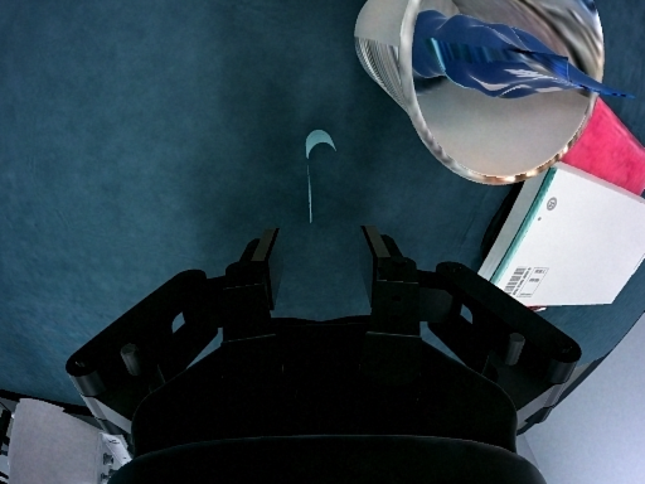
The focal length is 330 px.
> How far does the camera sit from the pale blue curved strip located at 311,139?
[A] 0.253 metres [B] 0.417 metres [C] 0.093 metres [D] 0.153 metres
D
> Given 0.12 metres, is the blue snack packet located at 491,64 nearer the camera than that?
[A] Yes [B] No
A
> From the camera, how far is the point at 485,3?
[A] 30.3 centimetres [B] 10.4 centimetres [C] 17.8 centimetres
B
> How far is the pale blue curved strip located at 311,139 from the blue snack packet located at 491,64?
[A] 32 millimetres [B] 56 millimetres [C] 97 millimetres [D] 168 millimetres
C
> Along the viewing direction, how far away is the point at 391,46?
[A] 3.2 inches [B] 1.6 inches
A
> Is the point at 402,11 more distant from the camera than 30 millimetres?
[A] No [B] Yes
B
